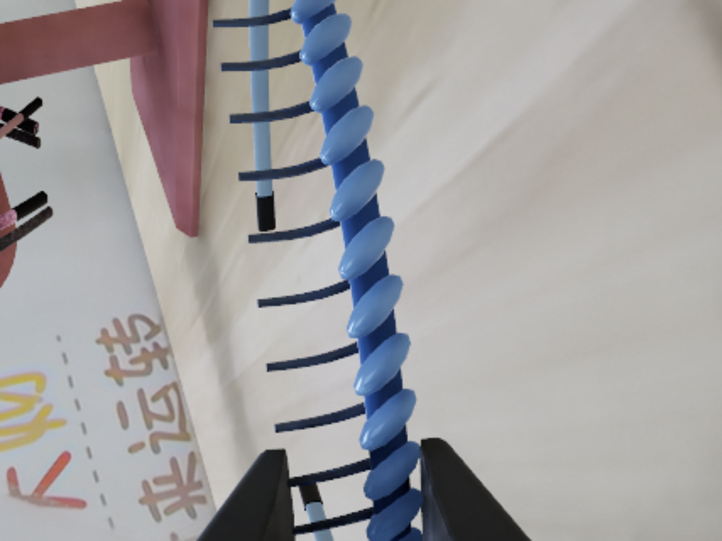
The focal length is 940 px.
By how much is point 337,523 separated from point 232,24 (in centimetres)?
6.6

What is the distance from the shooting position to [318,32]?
116 millimetres

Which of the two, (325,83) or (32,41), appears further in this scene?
(32,41)

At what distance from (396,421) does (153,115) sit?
16.85 inches

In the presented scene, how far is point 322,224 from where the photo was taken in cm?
11.3

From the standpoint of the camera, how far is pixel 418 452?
0.114 metres

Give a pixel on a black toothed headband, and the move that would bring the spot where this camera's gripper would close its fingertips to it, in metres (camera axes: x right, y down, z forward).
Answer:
(48, 213), offset (-0.160, -0.056, 0.362)

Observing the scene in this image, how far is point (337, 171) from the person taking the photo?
0.112 metres

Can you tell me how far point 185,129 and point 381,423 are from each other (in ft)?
1.167

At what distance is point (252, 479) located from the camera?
0.350 feet

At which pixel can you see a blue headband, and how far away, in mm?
(328, 70), 114 mm

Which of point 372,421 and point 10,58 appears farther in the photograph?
point 10,58

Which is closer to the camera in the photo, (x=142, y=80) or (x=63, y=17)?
(x=63, y=17)

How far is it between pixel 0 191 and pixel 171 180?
86 mm

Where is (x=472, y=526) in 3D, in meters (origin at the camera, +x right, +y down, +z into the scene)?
(0.011, 0.025, 0.090)

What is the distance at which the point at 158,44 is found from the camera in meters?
0.442

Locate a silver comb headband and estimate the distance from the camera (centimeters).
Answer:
[19, 119], 42.7 centimeters

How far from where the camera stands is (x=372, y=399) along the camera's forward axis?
112 millimetres

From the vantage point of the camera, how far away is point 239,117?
4.52 inches

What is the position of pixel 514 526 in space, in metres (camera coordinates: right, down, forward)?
(0.015, 0.025, 0.090)
